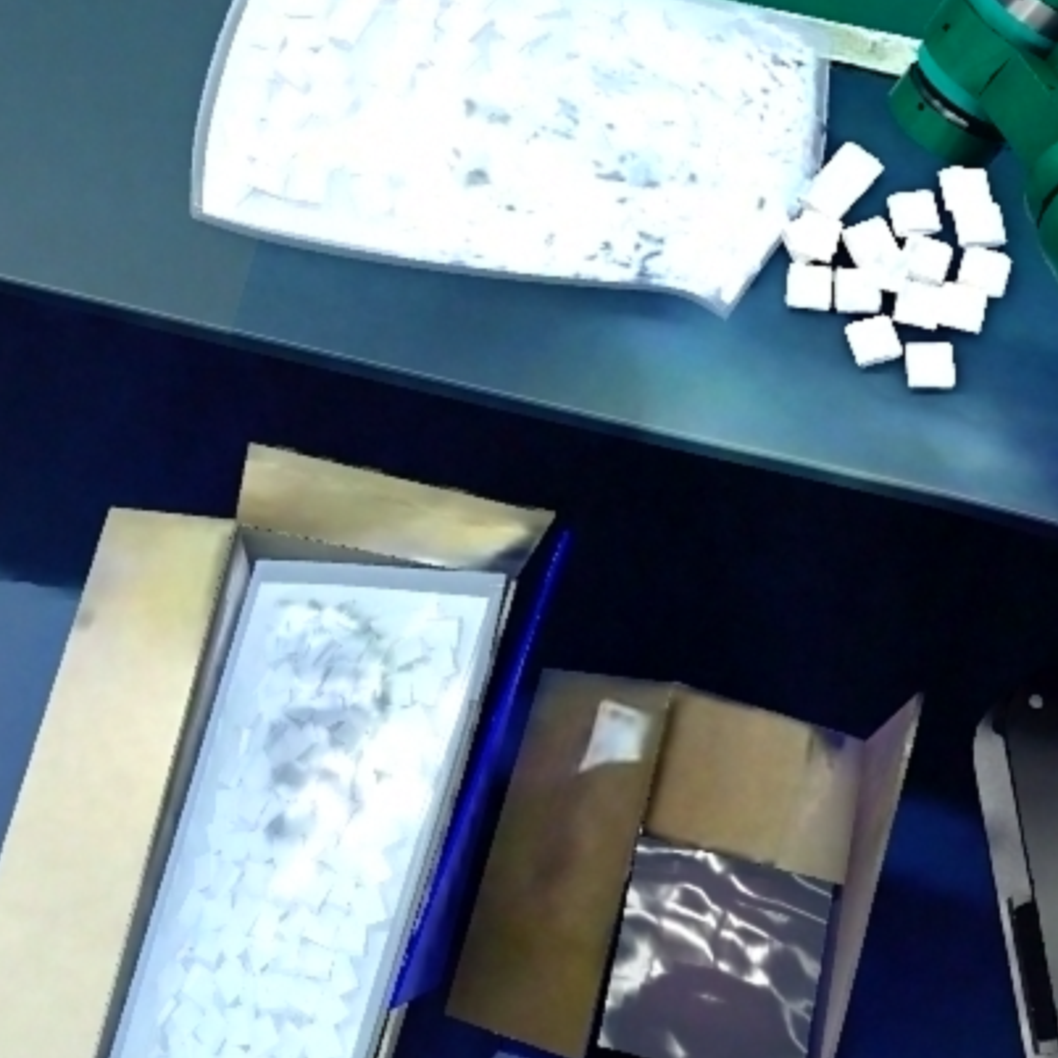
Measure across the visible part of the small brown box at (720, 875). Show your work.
Real size: about 31.9 cm
Opposite edges: (500, 820), (870, 913)
Size in pixels = sqrt((870 - 500)^2 + (913 - 820)^2) = 382 px
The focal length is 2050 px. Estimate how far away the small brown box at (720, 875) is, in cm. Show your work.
Depth = focal length * real size / size in pixels = 2050 * 31.9 / 382 = 171.2 cm
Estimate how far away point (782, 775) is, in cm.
179.4
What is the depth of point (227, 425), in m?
2.338
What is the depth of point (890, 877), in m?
2.162
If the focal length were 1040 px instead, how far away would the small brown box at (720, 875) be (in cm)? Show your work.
Depth = focal length * real size / size in pixels = 1040 * 31.9 / 382 = 86.8 cm
